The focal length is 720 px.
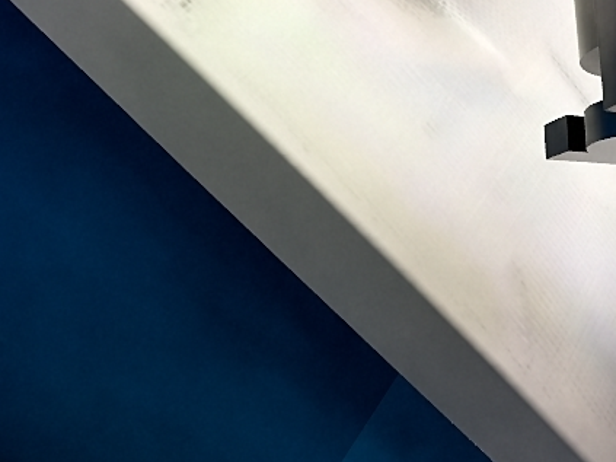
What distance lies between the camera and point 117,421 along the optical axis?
80.2 centimetres

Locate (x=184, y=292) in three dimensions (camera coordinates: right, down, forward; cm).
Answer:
(-15.4, 7.3, 88.6)

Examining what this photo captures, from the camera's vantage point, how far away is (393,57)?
0.556ft

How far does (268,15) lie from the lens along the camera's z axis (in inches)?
6.16

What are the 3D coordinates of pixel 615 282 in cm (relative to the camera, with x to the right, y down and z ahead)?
(8.3, 1.2, 18.4)

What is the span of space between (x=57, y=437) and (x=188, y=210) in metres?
0.33

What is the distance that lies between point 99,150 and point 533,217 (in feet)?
2.59

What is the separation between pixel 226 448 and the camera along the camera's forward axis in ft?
2.79

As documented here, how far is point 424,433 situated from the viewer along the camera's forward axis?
38.46 inches

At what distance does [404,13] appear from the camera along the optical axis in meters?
0.17

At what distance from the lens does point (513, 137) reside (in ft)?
0.59

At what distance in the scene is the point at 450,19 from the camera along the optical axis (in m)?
0.18

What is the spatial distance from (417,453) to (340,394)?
146mm

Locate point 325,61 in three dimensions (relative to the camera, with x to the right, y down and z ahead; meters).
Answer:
(0.003, -0.038, 0.160)

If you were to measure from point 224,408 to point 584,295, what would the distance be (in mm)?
737

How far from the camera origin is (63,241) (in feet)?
2.75
